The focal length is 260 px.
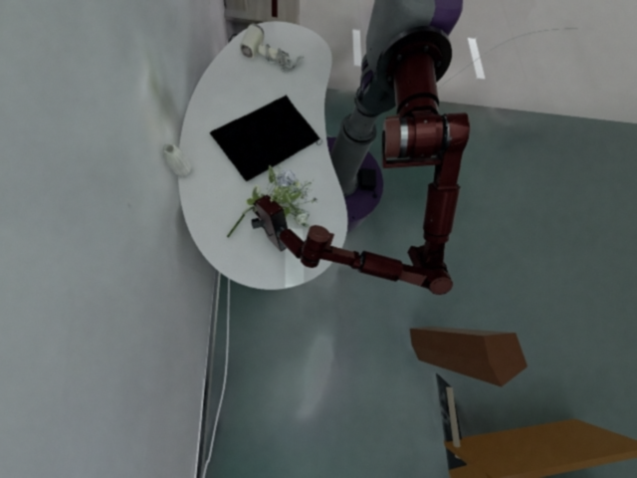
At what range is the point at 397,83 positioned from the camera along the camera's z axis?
0.615 meters

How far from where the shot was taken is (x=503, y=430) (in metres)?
1.539

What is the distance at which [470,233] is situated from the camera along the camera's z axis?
74.30 inches

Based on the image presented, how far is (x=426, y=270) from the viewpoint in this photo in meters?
0.705

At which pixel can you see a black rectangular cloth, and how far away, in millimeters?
[251,145], 976 millimeters

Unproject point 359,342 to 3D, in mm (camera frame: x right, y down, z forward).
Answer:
(249, 622, 1559)

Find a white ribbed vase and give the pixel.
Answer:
(179,162)

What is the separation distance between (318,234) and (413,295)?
128.8 centimetres

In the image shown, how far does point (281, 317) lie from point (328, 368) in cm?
40.4

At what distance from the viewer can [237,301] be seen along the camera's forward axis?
152.1 cm

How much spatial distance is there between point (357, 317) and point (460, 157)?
1.223 m

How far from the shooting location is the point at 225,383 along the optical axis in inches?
54.92

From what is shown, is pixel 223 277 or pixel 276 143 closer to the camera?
pixel 276 143

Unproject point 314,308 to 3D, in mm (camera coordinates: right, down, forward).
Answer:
(-27, 422, 1575)

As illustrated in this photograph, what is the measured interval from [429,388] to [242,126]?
172.4cm

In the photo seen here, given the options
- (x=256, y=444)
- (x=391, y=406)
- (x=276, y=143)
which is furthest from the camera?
(x=391, y=406)

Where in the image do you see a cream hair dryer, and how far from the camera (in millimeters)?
(253,46), 1051 millimeters

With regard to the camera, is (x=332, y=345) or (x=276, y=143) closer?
(x=276, y=143)

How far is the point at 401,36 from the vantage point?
0.575m

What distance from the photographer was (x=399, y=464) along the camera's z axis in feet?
4.627
